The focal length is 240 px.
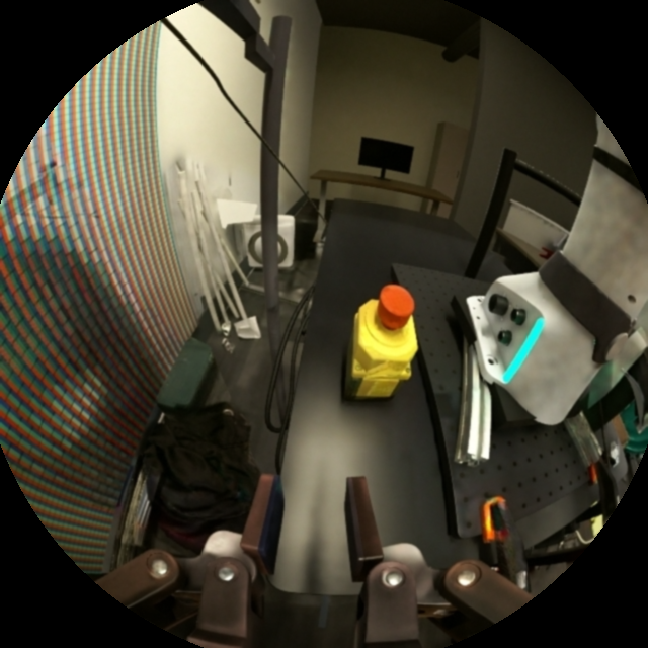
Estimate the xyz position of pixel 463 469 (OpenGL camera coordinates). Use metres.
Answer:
(0.130, -0.136, -0.167)

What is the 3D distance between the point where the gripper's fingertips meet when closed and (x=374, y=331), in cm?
14.0

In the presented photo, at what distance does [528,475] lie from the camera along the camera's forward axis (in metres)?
0.15

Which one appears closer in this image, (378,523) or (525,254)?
(378,523)

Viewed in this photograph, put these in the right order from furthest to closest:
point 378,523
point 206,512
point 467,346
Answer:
point 206,512, point 467,346, point 378,523

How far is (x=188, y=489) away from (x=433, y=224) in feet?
4.74

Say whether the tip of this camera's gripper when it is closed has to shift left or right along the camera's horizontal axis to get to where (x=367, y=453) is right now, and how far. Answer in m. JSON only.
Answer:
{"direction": "right", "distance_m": 0.045}

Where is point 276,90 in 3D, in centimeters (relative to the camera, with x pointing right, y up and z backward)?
(-7.5, 37.3, -24.4)

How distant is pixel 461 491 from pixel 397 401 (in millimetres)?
122

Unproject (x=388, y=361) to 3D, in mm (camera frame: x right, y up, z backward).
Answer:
(52, -31, -185)

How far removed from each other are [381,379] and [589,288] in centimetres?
20.7

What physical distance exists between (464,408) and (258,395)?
3.527ft

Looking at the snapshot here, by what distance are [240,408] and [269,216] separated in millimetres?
954

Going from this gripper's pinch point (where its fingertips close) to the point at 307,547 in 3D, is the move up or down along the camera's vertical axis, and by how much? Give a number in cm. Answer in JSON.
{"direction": "down", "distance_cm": 11.2}

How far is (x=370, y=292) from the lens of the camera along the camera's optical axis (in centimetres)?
40.3

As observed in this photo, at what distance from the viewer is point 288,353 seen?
53.18 inches

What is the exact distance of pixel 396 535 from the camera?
13.9 centimetres

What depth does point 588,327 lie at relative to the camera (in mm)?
109

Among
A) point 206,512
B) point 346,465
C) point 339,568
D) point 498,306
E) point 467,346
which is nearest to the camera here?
point 339,568

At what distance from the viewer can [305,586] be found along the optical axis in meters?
0.10

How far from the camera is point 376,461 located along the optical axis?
19.4 centimetres

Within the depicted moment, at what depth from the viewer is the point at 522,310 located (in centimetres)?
18.4

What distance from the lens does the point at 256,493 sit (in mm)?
64

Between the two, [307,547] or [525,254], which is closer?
[307,547]

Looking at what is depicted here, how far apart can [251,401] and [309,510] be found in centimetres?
103.4

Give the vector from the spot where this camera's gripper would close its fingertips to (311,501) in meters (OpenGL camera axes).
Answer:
(-0.007, -0.084, -0.084)

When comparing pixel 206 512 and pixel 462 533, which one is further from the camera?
pixel 206 512
